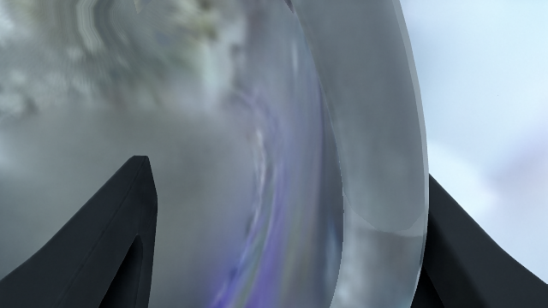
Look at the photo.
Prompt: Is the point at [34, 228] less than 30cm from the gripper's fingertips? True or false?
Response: true

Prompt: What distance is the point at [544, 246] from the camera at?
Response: roughly 19.1cm

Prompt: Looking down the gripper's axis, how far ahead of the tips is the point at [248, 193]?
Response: roughly 4.5cm

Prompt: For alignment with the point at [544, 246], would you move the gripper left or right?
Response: right

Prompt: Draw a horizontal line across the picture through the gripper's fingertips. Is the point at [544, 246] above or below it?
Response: below

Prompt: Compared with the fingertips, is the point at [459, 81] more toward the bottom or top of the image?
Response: top

